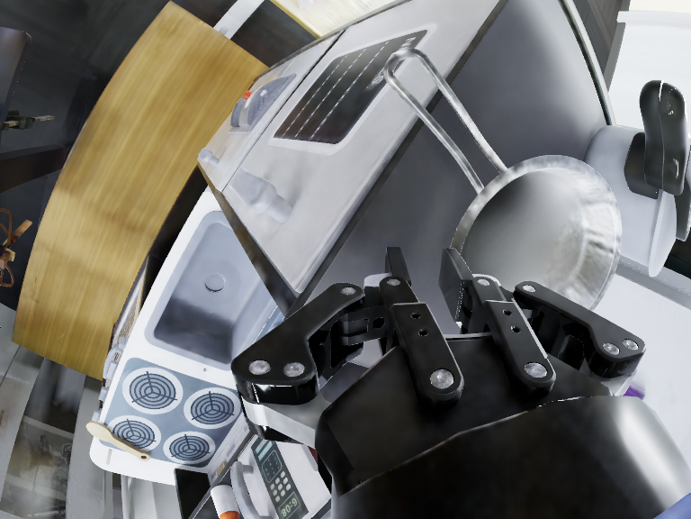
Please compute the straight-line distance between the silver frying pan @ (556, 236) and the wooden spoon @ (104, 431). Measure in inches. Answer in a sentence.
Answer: A straight line from the silver frying pan @ (556, 236) to the wooden spoon @ (104, 431) would be 29.8 inches long.
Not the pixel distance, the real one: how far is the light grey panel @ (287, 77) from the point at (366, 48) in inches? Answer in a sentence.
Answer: Measured point to point, the light grey panel @ (287, 77) and the point at (366, 48) are 7.6 inches apart.
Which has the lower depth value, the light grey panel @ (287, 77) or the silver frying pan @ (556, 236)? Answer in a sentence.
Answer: For the light grey panel @ (287, 77) versus the silver frying pan @ (556, 236), closer to the camera is the silver frying pan.
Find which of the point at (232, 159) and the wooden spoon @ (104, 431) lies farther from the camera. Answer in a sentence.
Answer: Between the point at (232, 159) and the wooden spoon @ (104, 431), the object deeper in the scene is the wooden spoon @ (104, 431).
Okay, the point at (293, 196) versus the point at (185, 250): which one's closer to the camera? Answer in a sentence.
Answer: The nearer to the camera, of the point at (293, 196) and the point at (185, 250), is the point at (293, 196).
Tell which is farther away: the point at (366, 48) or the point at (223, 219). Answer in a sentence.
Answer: Between the point at (366, 48) and the point at (223, 219), the object deeper in the scene is the point at (223, 219).
